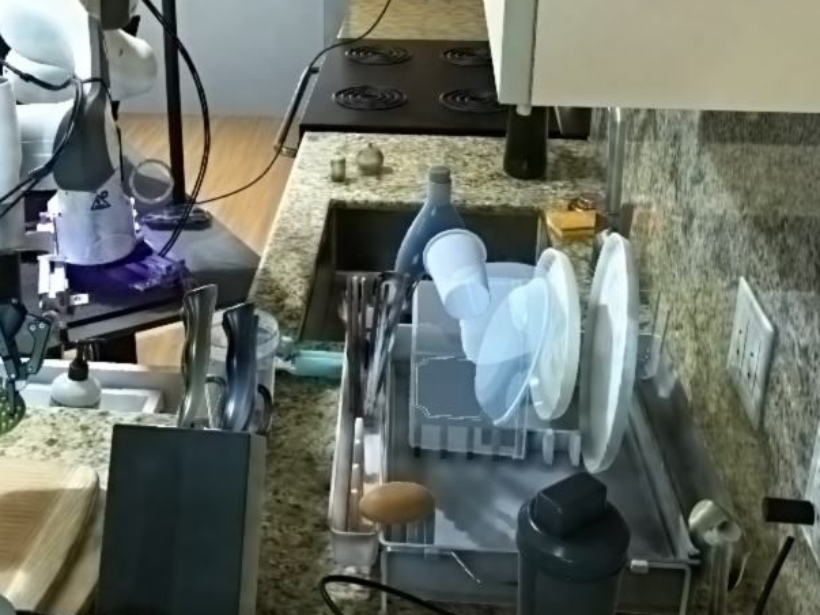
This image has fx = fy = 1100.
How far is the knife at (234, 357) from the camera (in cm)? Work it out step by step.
True size ≈ 11.5 cm
Opposite edges: (229, 431), (239, 304)
Apparent size = √((239 − 229)² + (431 − 304)²) = 127 px
Depth = focal length × true size / apparent size = 1100 × 11.5 / 127 = 99.6 cm
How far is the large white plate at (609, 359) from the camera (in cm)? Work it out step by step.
True size ≈ 25.8 cm
Opposite edges: (598, 471), (620, 235)
Apparent size = √((620 − 598)² + (471 − 235)²) = 237 px
Depth = focal length × true size / apparent size = 1100 × 25.8 / 237 = 119.7 cm
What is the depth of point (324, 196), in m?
2.072
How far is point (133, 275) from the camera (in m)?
2.010
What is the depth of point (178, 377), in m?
1.584
